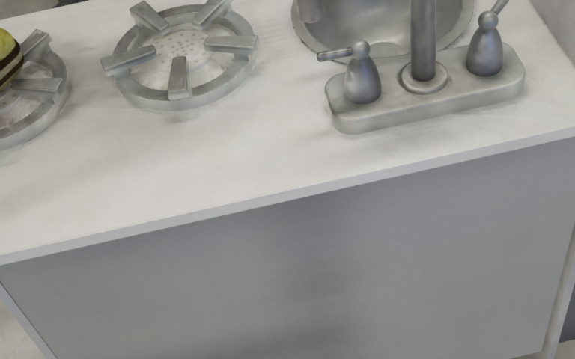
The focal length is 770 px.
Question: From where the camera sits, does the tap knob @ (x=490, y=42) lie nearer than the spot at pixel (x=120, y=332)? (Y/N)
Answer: Y.

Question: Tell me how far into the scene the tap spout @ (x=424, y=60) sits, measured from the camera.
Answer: 588 millimeters.

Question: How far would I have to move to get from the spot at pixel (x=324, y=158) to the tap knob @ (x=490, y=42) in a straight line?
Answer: 154 millimeters.

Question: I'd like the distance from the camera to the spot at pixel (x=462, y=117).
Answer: 604 millimeters.

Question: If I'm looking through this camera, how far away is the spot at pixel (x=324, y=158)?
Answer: 594 millimeters.

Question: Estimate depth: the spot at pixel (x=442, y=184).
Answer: 619 millimeters.

